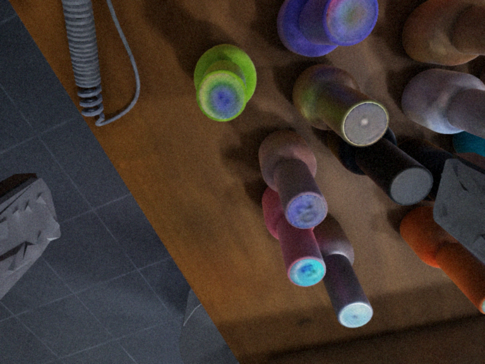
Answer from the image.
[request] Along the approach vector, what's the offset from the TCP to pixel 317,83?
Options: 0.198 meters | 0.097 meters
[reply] 0.097 meters
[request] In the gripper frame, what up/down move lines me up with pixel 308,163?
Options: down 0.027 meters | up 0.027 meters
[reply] down 0.027 meters
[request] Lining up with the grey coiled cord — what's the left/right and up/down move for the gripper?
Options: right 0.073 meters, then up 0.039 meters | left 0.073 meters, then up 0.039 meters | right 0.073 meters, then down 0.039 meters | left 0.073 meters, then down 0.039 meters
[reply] left 0.073 meters, then up 0.039 meters
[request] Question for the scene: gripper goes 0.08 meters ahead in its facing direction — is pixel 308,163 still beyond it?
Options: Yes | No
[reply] Yes
